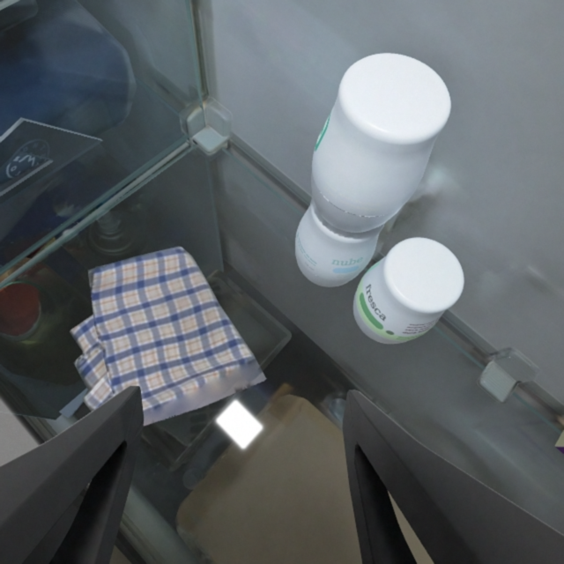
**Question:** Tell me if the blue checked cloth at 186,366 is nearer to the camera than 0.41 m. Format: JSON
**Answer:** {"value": true}

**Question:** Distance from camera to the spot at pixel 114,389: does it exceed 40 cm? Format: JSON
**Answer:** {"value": false}

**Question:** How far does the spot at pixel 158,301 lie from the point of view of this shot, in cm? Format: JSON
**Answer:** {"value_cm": 28.9}

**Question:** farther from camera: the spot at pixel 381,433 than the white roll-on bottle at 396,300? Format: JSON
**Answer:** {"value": false}

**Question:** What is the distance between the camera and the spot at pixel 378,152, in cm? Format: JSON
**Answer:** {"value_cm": 16.6}

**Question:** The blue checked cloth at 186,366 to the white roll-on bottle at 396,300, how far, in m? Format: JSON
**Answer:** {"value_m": 0.143}

